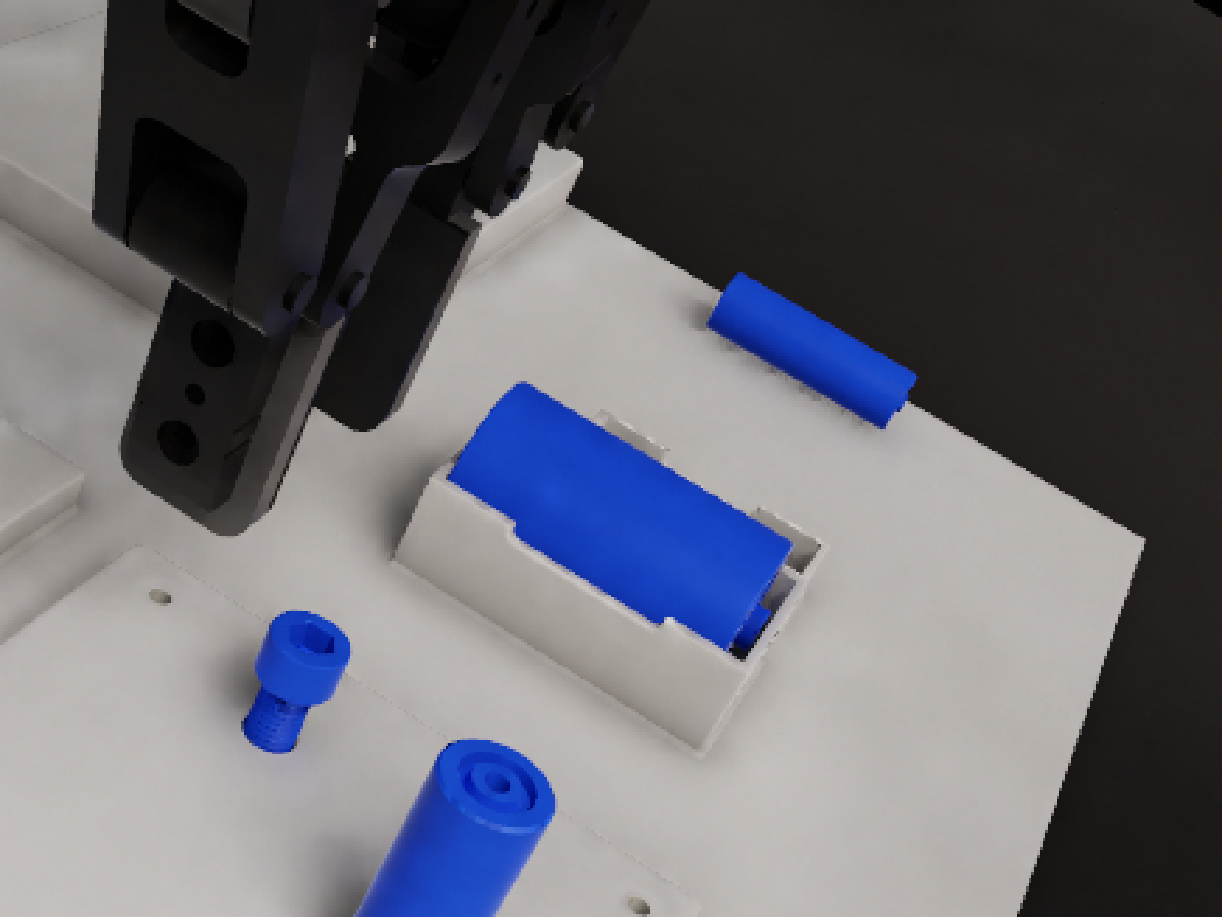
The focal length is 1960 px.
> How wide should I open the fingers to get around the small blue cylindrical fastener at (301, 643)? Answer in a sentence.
To fit around the small blue cylindrical fastener at (301, 643), the fingers should spread 12mm.
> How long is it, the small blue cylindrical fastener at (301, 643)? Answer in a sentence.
The maximum extent of the small blue cylindrical fastener at (301, 643) is roughly 22mm.
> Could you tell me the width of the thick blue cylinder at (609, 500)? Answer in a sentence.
Width-wise, the thick blue cylinder at (609, 500) comes in at 26mm.
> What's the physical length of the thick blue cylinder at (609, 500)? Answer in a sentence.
The real-world length of the thick blue cylinder at (609, 500) comes to approximately 62mm.
